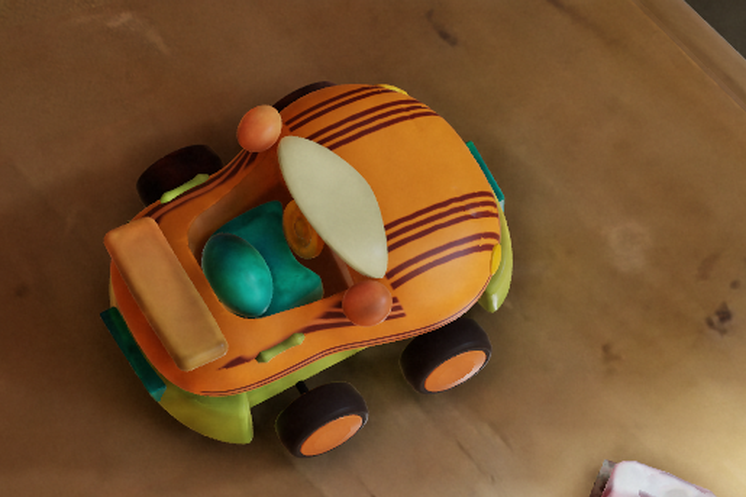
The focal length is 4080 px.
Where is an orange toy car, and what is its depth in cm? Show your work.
Position in the image: (320, 258)
Endpoints: (131, 366), (490, 174)
Span in the image = √((490 − 131)² + (366 − 174)²) = 407 px
True span ≈ 12.1 cm
Depth = focal length × true span ÷ span in the image = 4080 × 12.1 ÷ 407 = 121.3 cm
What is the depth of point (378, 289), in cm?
117.9
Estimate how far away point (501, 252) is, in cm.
121.6
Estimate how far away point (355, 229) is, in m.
1.18
